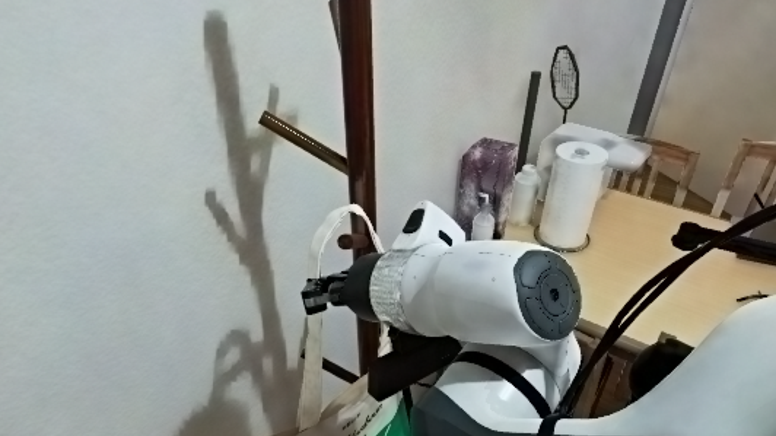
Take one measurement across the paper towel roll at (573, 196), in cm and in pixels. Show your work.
Real size ≈ 13.4 cm
Endpoints: (547, 191), (594, 201)
Size in pixels = √((594 − 547)² + (201 − 191)²) = 48 px
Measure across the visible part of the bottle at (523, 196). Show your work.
Real size ≈ 19.6 cm
Endpoints: (518, 225), (530, 164)
Size in pixels = √((530 − 518)² + (225 − 164)²) = 62 px
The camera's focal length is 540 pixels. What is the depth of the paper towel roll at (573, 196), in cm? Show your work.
Depth = focal length × real size ÷ size in pixels = 540 × 13.4 ÷ 48 = 150.8 cm
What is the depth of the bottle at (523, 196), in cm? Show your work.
Depth = focal length × real size ÷ size in pixels = 540 × 19.6 ÷ 62 = 170.7 cm
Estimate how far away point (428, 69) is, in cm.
122.5
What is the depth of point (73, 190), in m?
0.645
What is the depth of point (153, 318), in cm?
81.8
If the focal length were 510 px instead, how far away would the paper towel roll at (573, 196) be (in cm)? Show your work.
Depth = focal length × real size ÷ size in pixels = 510 × 13.4 ÷ 48 = 142.4 cm
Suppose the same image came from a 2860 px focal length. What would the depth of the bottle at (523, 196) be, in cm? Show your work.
Depth = focal length × real size ÷ size in pixels = 2860 × 19.6 ÷ 62 = 904.1 cm
